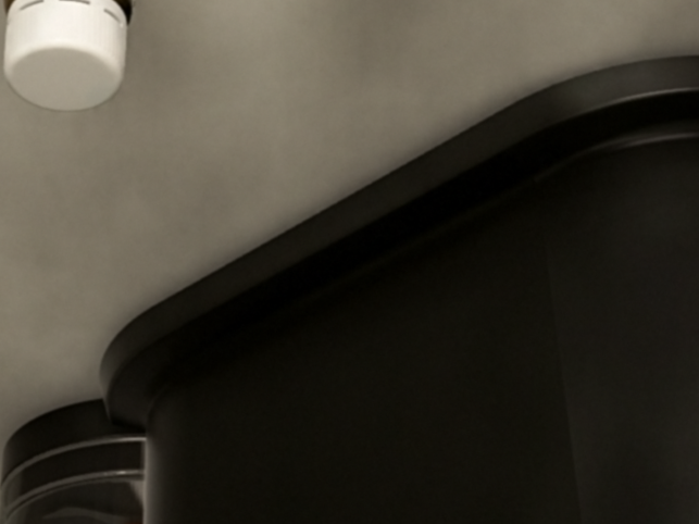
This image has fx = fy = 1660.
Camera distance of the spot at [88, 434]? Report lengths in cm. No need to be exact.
approx. 57 cm
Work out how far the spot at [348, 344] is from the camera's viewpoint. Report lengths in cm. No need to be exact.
approx. 48 cm
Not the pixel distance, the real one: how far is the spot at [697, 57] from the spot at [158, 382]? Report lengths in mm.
approx. 209 mm
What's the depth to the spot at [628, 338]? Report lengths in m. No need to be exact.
approx. 0.41 m
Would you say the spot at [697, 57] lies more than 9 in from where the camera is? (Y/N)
Y
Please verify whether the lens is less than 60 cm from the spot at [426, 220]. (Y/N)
Y
